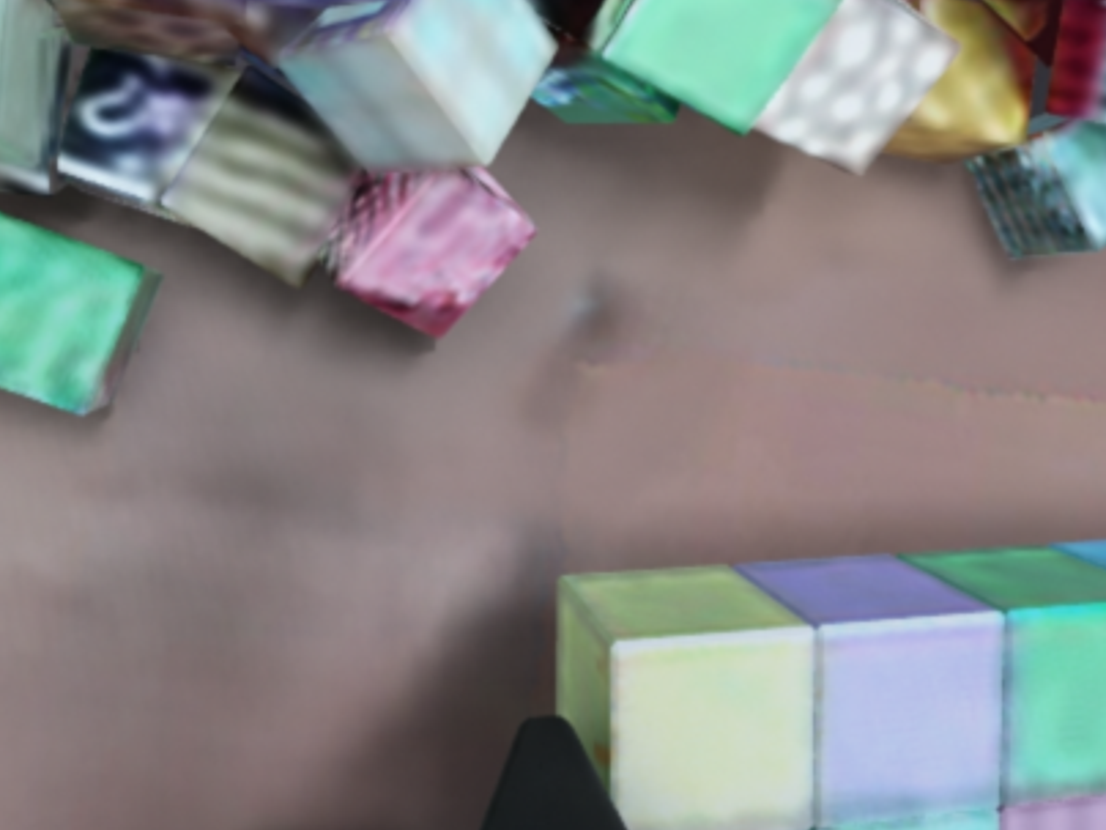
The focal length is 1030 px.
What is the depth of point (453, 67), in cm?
10.9
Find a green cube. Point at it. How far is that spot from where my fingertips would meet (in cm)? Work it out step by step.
Where the fingertips would meet: pixel (546, 764), depth ≈ 10.5 cm
Green cube: pixel (61, 302), depth ≈ 12.8 cm
Forward = object depth − fingertip depth = 12.8 − 10.5 = 2.3 cm
Right of the fingertips ≈ -5.9 cm
Down from the fingertips ≈ -4.7 cm
Straight-line distance = √(forward² + right² + down²) = √(2.3² + (-5.9)² + (-4.7)²) = 7.9 cm
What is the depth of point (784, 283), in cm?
16.7
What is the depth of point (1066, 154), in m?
0.154
